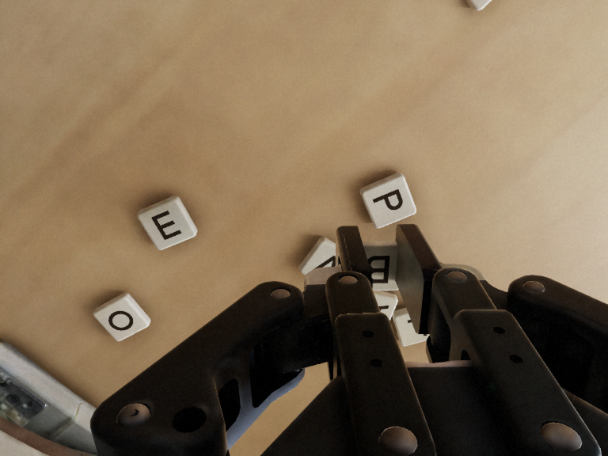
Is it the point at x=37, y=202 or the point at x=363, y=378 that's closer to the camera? The point at x=363, y=378
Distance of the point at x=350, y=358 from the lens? 93mm
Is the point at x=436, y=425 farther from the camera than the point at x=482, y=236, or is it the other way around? The point at x=482, y=236
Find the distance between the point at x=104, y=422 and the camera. 84mm
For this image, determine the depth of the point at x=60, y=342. 228mm
